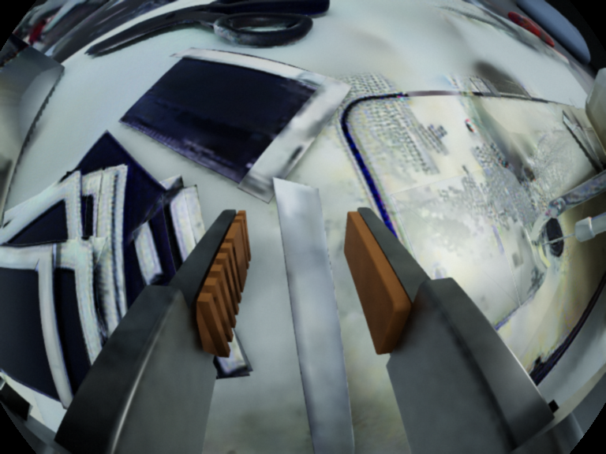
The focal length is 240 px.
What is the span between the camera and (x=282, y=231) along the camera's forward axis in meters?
0.08

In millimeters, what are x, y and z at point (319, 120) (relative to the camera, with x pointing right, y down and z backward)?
(7, -46, -96)

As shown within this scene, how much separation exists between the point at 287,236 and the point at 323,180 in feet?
0.09

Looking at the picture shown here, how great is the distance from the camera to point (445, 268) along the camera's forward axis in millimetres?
83

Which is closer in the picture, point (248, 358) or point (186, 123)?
point (248, 358)

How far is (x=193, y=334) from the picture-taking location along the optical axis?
1.30 inches

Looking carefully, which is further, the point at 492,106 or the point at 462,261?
the point at 492,106

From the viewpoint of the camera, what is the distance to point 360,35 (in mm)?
128

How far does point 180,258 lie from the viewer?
3.04 inches

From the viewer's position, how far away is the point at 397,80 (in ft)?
0.37

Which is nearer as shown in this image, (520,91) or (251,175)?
(251,175)

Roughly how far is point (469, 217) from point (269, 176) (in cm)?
8.8

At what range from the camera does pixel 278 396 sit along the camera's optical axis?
0.07m

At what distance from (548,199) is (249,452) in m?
0.21

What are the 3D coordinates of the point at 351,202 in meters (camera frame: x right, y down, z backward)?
(0.018, -0.009, -0.090)

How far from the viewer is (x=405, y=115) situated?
0.341 feet

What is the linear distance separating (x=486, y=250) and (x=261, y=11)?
199 mm
